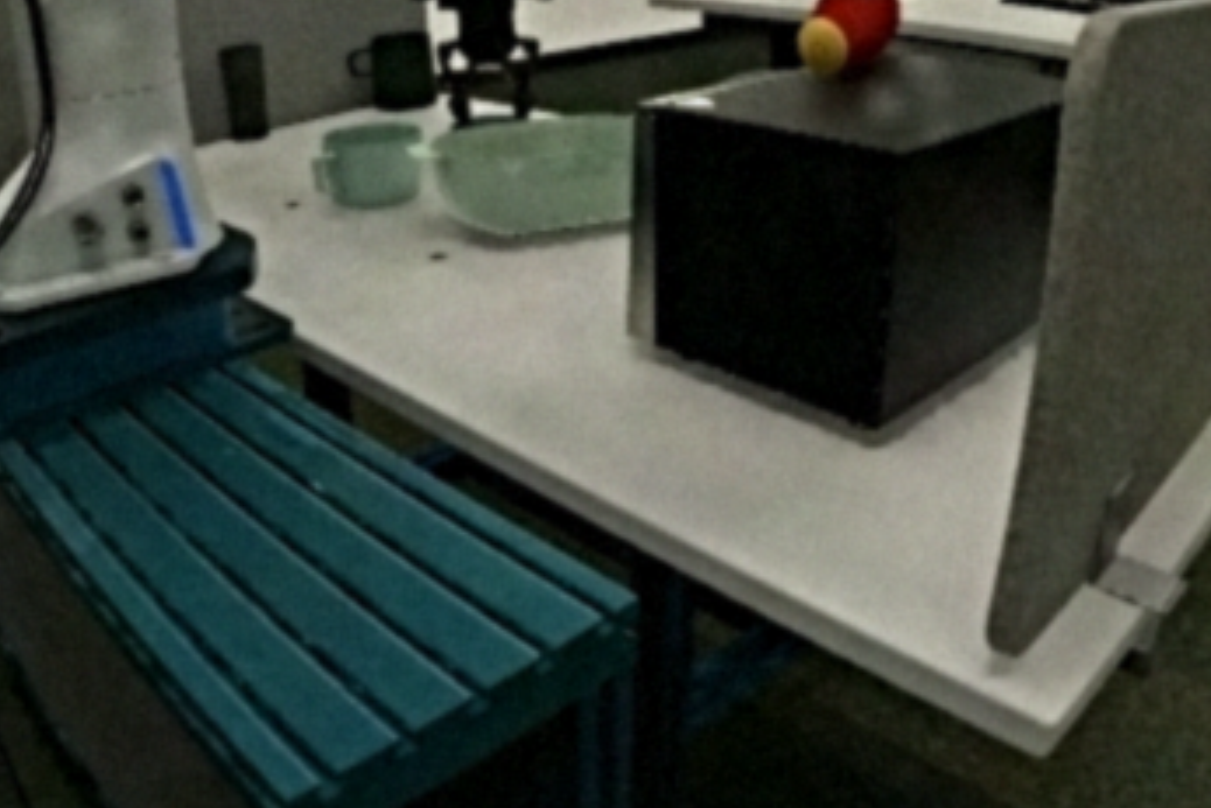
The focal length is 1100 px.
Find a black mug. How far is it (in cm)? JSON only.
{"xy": [397, 61], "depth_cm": 180.5}
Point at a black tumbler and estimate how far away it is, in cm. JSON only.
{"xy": [250, 110], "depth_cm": 169.0}
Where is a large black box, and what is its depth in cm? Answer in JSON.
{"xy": [806, 208], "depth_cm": 69.7}
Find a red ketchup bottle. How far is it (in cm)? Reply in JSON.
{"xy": [838, 36], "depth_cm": 81.9}
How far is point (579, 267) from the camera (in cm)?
107.5
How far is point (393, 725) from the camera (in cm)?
52.0
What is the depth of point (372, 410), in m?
2.106
